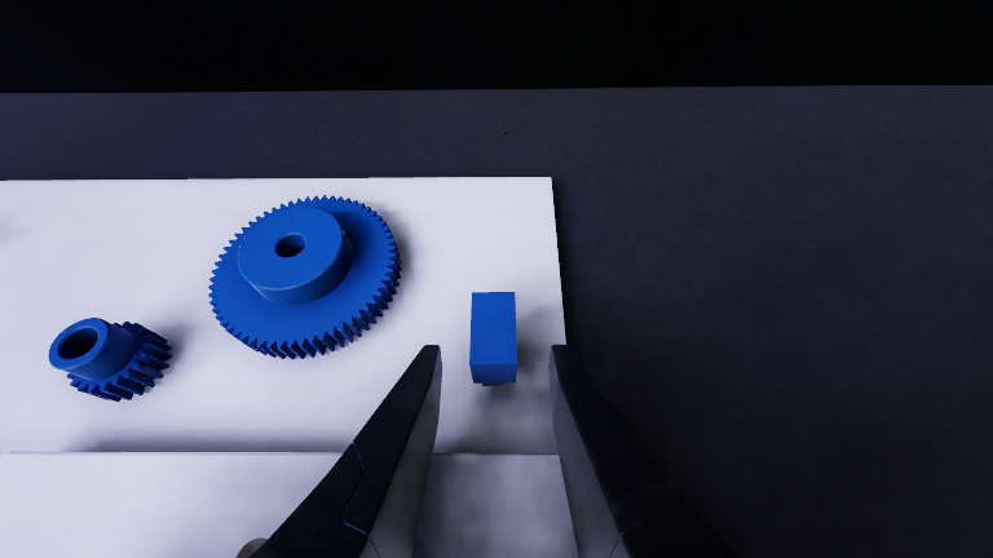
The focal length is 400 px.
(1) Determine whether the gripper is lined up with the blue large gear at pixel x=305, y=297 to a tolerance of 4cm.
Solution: no
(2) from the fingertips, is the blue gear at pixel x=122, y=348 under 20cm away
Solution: yes
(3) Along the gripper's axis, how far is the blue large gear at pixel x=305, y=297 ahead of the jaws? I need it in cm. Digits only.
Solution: 2
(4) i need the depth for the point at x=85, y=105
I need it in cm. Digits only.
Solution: 21
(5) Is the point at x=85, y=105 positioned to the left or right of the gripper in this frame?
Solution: left
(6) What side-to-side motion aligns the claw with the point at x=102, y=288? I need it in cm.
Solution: 14 to the left
